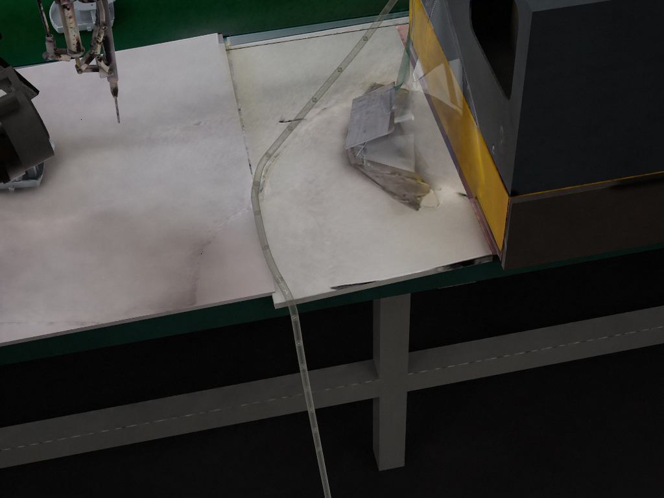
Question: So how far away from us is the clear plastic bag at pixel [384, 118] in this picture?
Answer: around 1103 millimetres

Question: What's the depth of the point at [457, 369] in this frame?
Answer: around 1631 millimetres

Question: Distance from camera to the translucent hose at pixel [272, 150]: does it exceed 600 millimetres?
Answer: yes

